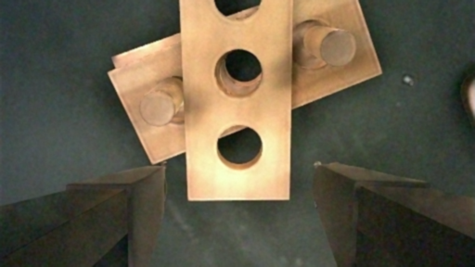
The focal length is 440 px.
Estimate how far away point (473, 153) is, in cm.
14.1
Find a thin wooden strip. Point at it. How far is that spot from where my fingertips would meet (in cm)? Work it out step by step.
Where the fingertips would meet: pixel (240, 172), depth ~ 11.5 cm
Thin wooden strip: pixel (211, 109), depth ~ 11.5 cm
Ahead = object depth - fingertip depth = 11.5 - 11.5 = 0.0 cm
Right of the fingertips ~ -0.8 cm
Down from the fingertips ~ -1.6 cm
Straight-line distance = sqrt(ahead**2 + right**2 + down**2) = sqrt(0.0**2 + (-0.8)**2 + (-1.6)**2) = 1.8 cm
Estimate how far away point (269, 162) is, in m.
0.119
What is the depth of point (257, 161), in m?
0.119
